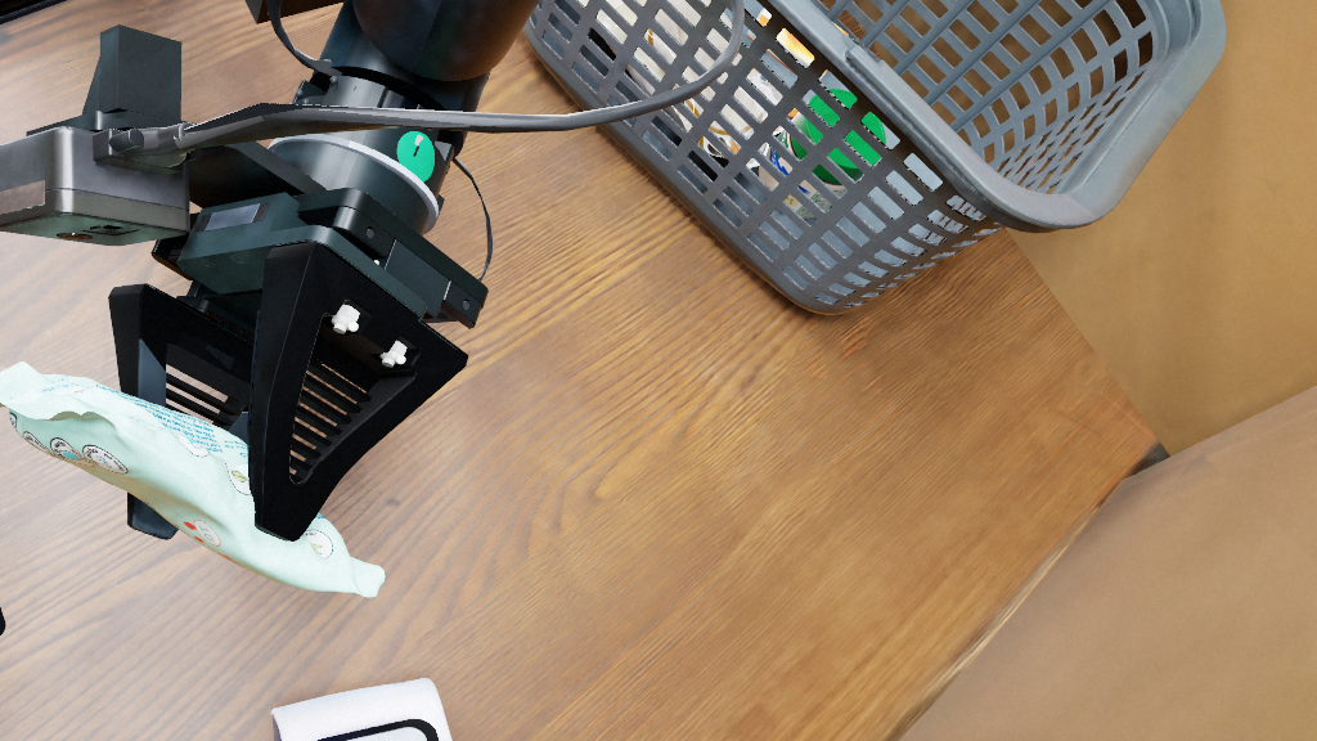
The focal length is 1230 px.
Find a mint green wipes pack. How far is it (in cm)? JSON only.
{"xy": [53, 417], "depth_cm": 30.6}
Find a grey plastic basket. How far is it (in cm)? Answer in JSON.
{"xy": [787, 255], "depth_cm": 89.0}
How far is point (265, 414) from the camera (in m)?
0.349
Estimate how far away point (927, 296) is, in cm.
101.7
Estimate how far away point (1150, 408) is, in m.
1.048
